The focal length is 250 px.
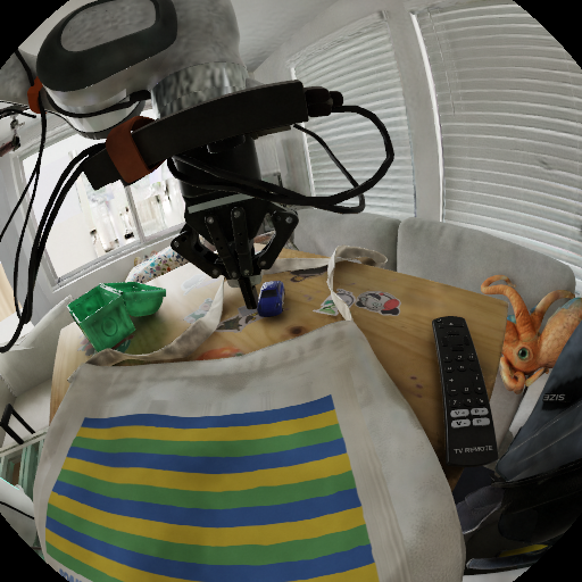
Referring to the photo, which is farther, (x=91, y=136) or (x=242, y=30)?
(x=242, y=30)

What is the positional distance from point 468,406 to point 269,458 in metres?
0.14

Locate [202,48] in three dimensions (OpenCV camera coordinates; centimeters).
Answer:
(-6.6, -18.2, 11.8)

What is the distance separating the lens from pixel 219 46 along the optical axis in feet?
0.40

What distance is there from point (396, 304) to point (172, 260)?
1600mm

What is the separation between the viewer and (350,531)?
3.57 inches

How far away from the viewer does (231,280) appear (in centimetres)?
24.6

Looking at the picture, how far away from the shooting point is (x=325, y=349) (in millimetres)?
208

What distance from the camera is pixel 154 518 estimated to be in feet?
0.31

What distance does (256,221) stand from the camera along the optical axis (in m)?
0.21

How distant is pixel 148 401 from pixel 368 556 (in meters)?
0.21

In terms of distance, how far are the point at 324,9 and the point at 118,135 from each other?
1886 mm

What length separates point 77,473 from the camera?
118mm

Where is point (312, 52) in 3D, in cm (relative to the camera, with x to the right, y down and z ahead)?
(14.0, -159.1, 114.6)

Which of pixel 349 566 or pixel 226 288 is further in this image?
pixel 226 288

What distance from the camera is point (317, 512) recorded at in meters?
0.11
